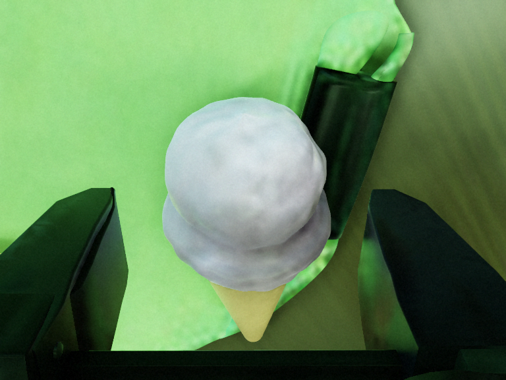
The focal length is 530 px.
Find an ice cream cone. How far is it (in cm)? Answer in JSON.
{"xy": [231, 192], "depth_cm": 10.1}
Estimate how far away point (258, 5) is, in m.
0.124
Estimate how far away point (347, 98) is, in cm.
12.5
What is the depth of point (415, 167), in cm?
14.8
